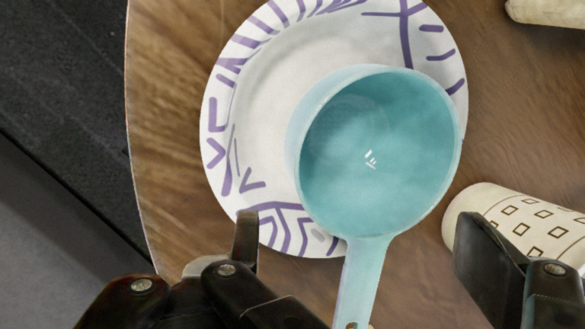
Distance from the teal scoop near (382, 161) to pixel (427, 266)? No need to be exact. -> about 10cm
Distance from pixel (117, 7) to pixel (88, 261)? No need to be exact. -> about 61cm
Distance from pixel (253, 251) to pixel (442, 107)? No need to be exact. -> about 16cm
